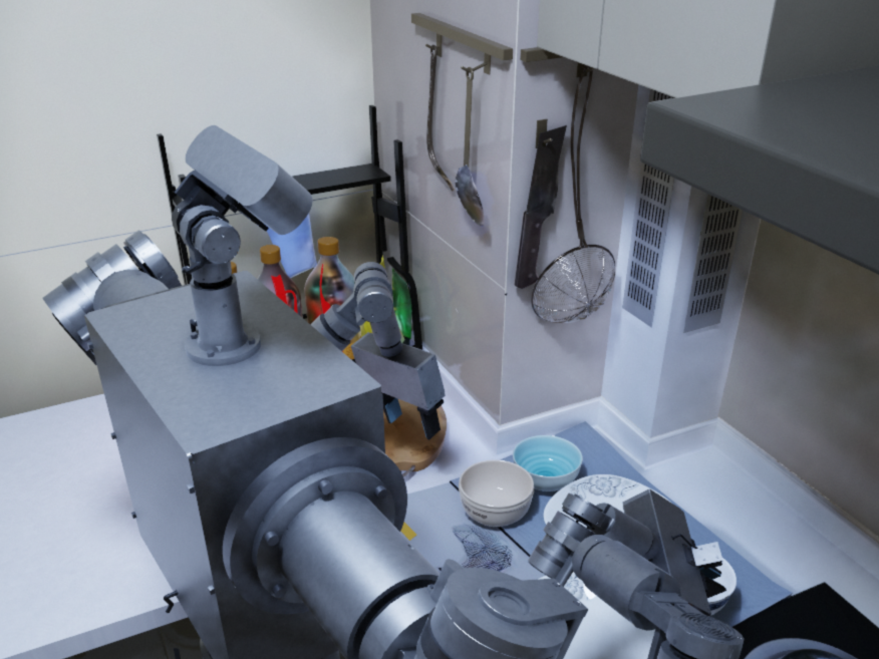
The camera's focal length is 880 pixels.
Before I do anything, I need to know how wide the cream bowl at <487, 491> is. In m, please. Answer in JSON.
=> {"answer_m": 0.12}
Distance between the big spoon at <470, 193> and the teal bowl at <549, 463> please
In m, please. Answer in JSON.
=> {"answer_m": 0.50}
